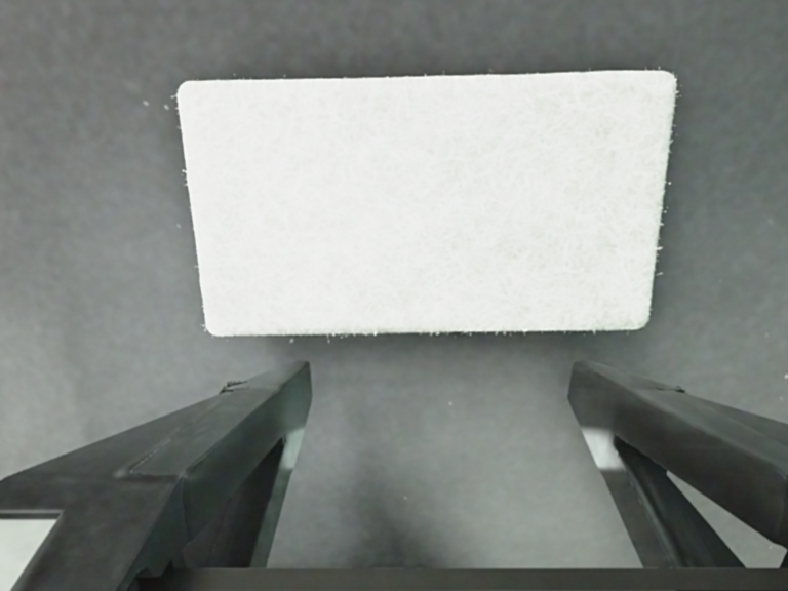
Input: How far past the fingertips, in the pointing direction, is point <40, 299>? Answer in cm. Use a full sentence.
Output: In the gripper's forward direction, the gap from the tips to point <40, 299> measures 2.3 centimetres.
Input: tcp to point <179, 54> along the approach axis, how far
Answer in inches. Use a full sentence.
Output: Counting only the direction the gripper points, point <179, 54> is ahead of the jaw tips by 1.3 inches.
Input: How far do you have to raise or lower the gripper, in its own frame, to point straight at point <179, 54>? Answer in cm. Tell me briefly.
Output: Move 7.1 centimetres up.
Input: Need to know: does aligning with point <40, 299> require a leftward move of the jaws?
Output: yes
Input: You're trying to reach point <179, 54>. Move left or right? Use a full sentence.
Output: To line up with point <179, 54>, the gripper must shift left.
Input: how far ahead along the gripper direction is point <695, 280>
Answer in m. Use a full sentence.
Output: Ignoring sideways offset, point <695, 280> is ahead of the fingertips along the tool axis by 0.026 metres.
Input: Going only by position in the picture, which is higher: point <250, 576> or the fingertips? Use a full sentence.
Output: The fingertips are higher in the picture.
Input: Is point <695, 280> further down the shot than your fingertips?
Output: No.
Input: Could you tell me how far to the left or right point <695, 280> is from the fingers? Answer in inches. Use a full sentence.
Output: To line the gripper up with point <695, 280>, it needs to move 2.9 inches right.
